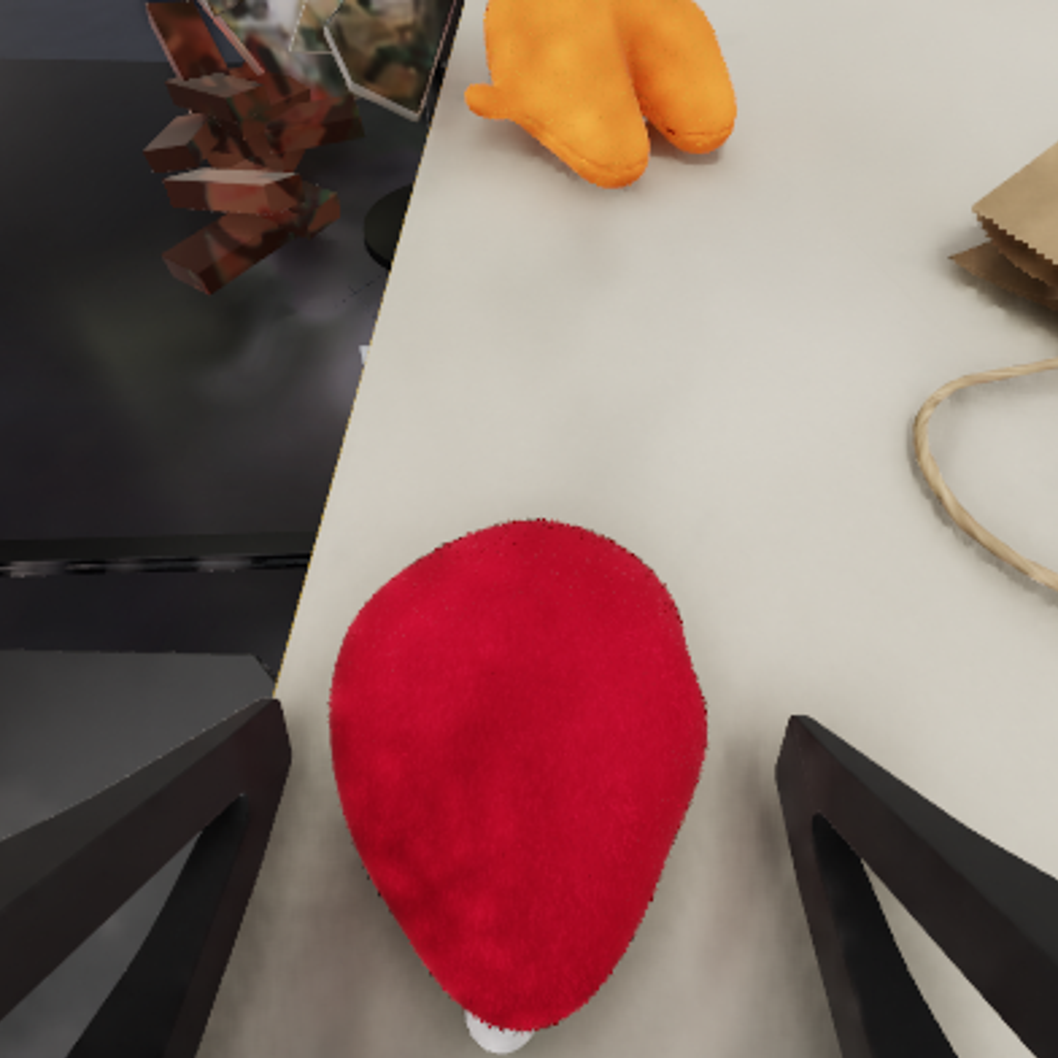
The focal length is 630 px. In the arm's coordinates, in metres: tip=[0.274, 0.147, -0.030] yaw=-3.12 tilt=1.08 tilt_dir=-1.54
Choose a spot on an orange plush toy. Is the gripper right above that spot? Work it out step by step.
Orange plush toy: at (608, 82)
Spot straight below the gripper: (534, 761)
Offset right in the image ≈ 0.017 m
Offset up in the image ≈ 0.223 m
Image right, in the arm's axes = (cos(yaw), sin(yaw)) = (cos(-3.12), sin(-3.12)) = (-1.000, -0.022)
Image up, in the arm's axes = (-sin(yaw), cos(yaw)) = (0.022, -1.000)
Move = offset right × image right + offset up × image up = 0.017 × (-1.000, -0.022) + 0.223 × (0.022, -1.000) = (-0.012, -0.223) m
New position = tip + move = (0.274, 0.147) + (-0.012, -0.223) = (0.262, -0.076) m
Length of the move = √((-0.012)² + (-0.223)²) = 0.223 m
Lined up (within 0.02 m)? 0.223 ≥ 0.02, so no
